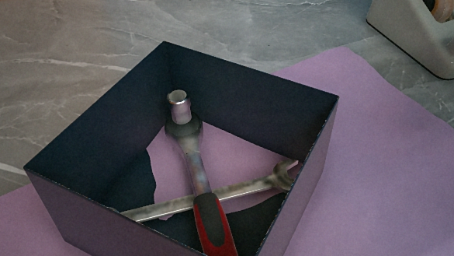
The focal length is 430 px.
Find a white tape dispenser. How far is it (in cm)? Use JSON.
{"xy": [441, 42], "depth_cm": 37.5}
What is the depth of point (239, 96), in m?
0.292
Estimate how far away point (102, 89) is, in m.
0.369
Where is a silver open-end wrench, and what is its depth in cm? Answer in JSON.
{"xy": [252, 186], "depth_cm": 28.6}
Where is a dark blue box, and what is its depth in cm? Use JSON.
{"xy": [83, 191], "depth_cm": 26.4}
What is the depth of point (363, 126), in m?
0.333
